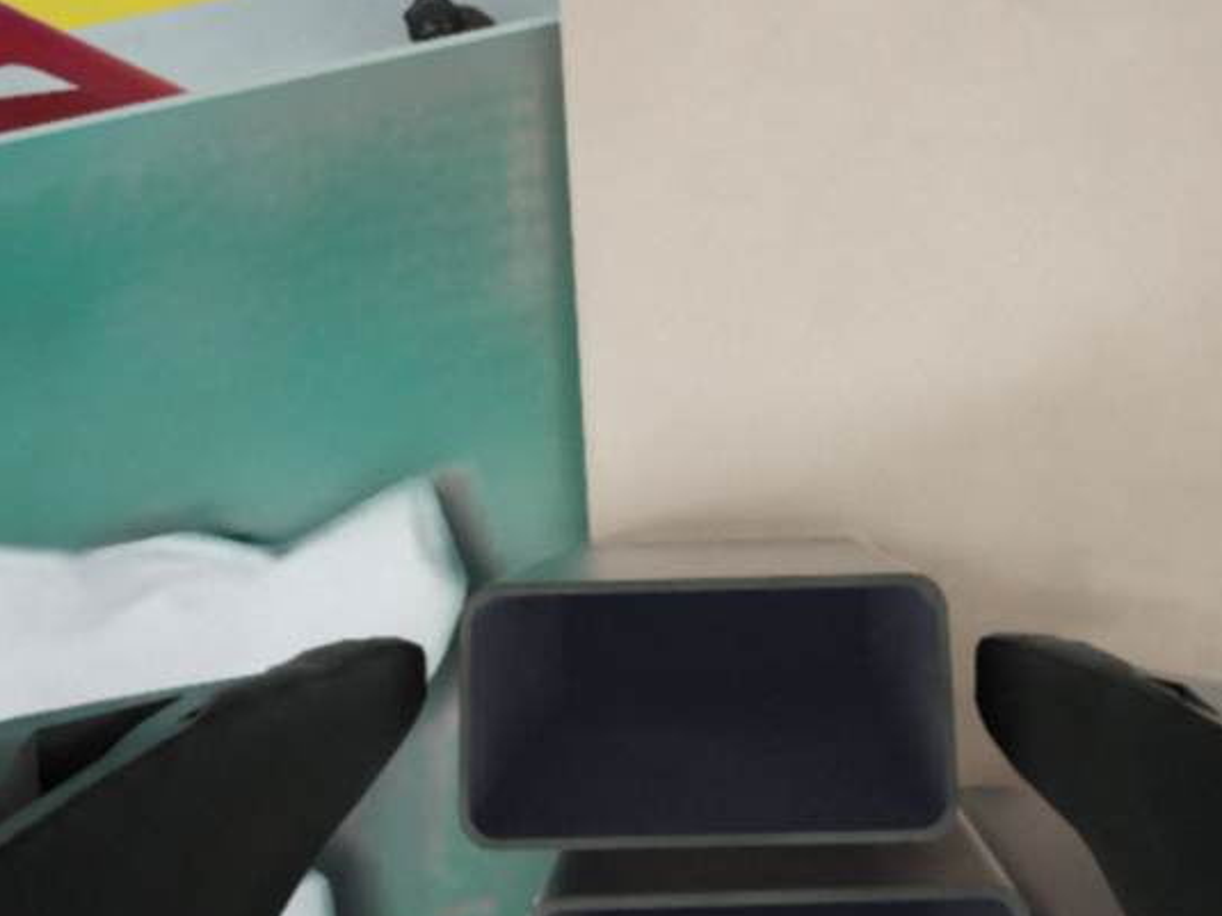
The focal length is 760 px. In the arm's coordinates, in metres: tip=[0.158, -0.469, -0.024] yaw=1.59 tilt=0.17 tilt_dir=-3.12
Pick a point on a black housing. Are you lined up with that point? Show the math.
Black housing: at (688, 654)
Spot straight below the gripper: (710, 634)
Error right in the picture ≈ -0.003 m
Error up in the picture ≈ -0.003 m
Picture right, in the arm's axes = (cos(yaw), sin(yaw)) = (cos(1.59), sin(1.59)) = (-0.019, 1.000)
Picture up, in the arm's axes = (-sin(yaw), cos(yaw)) = (-1.000, -0.019)
Move = error right × picture right + error up × picture up = -0.003 × (-0.019, 1.000) + (-0.003) × (-1.000, -0.019) = (0.003, -0.003) m
Goal = tip + move = (0.158, -0.469) + (0.003, -0.003) = (0.161, -0.472) m
Distance to move = √(0.003² + (-0.003)²) = 0.004 m
Lined up (within 0.02 m)? 0.004 < 0.02, so yes
